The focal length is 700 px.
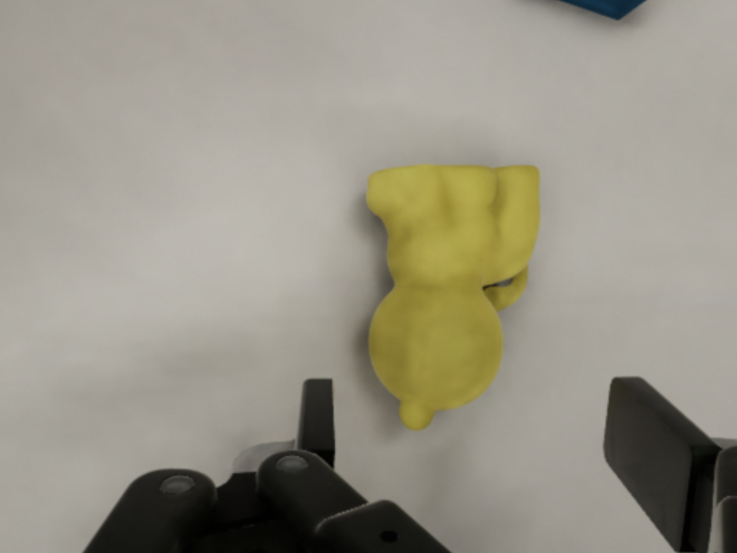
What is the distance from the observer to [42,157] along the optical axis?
220 mm

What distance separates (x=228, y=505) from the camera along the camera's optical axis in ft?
0.372

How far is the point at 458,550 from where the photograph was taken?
24.6 cm

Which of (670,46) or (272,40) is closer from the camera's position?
(272,40)

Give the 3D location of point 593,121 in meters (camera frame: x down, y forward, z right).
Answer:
(-0.062, 0.292, 0.091)

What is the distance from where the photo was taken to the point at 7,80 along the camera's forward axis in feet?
0.721

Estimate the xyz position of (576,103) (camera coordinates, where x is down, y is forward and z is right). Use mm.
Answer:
(-70, 290, 84)

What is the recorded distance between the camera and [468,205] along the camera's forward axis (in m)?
0.232

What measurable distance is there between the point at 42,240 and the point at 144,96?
58mm

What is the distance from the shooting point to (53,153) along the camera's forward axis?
22.1cm

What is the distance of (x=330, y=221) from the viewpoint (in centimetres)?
24.8

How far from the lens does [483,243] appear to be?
0.231m

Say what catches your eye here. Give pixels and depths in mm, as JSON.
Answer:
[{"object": "yellow toy", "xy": [496, 223], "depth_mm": 237}]

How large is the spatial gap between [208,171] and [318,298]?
5.7 centimetres

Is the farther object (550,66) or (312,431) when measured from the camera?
(550,66)

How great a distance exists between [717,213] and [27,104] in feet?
0.889

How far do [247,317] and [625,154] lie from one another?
170mm

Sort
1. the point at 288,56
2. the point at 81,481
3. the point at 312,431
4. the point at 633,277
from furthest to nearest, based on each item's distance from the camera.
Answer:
1. the point at 633,277
2. the point at 288,56
3. the point at 81,481
4. the point at 312,431
